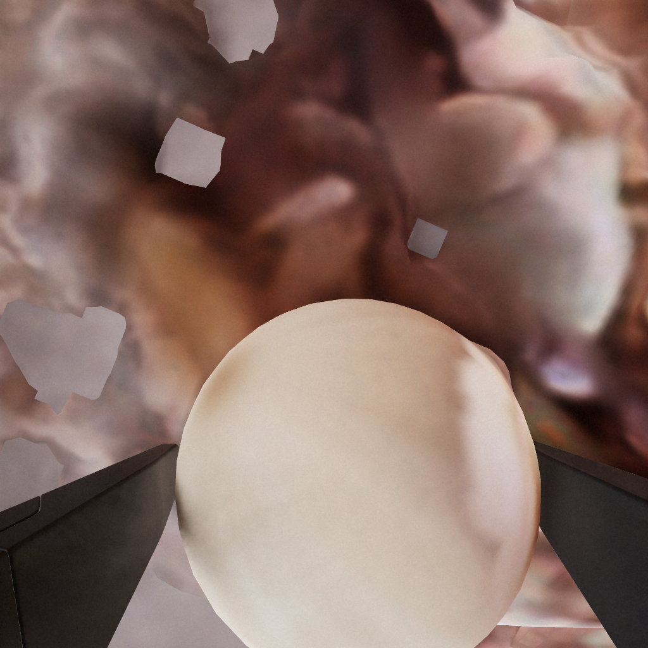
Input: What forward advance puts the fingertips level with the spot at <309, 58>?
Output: 0.049 m
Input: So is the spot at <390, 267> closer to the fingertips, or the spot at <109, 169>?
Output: The spot at <390, 267>
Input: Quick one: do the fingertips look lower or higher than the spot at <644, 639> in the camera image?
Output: Higher
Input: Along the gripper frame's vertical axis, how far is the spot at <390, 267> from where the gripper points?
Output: 0.049 m up
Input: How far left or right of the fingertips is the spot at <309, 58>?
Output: 0.011 m to the left
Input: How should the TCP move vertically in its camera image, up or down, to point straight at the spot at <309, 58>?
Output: Up
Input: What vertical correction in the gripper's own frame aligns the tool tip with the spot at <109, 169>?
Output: 0.080 m up
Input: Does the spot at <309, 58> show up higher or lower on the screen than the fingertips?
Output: Higher
